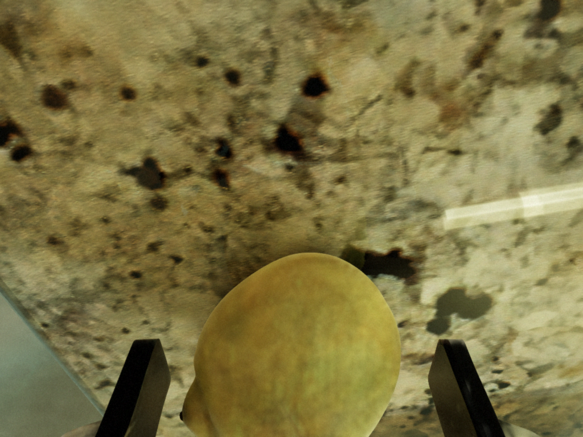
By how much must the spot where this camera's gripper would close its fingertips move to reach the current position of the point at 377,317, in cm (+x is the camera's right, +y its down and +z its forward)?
(2.1, -1.1, -2.9)

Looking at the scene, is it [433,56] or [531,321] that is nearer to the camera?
[433,56]

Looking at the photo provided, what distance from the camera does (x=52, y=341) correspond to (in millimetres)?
168

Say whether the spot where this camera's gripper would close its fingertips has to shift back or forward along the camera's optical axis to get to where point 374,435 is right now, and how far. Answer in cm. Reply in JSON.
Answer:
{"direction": "forward", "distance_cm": 7.4}

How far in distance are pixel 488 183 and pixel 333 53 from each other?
0.214 feet

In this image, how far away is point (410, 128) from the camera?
4.53 inches

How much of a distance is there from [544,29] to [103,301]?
0.171 m

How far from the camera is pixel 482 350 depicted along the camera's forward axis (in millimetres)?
171

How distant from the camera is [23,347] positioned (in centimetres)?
77.1

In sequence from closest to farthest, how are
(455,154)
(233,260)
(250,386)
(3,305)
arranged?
(250,386) → (455,154) → (233,260) → (3,305)

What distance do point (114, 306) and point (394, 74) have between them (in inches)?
5.28

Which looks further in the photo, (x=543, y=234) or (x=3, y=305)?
(x=3, y=305)

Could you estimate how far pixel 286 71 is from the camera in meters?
0.106

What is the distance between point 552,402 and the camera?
0.192 meters

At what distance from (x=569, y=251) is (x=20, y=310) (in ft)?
0.699

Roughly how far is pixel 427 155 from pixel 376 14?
1.72 inches

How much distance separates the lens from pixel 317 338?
98 mm

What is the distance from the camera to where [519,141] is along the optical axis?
11.7 centimetres

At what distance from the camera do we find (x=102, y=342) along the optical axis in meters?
0.168

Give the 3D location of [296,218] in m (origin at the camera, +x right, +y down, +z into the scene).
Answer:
(0.002, 0.000, 0.133)

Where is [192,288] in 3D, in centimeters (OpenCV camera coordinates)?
(-3.8, 2.7, 15.1)

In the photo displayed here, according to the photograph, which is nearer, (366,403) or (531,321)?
(366,403)

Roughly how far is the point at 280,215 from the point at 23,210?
3.43 inches

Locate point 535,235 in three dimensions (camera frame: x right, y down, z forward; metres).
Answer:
(0.085, 0.006, 0.136)

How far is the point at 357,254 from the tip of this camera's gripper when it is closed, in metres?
0.034

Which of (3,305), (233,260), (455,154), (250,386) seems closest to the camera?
(250,386)

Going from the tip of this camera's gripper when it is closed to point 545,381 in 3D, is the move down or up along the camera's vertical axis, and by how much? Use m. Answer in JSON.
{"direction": "down", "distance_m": 0.039}
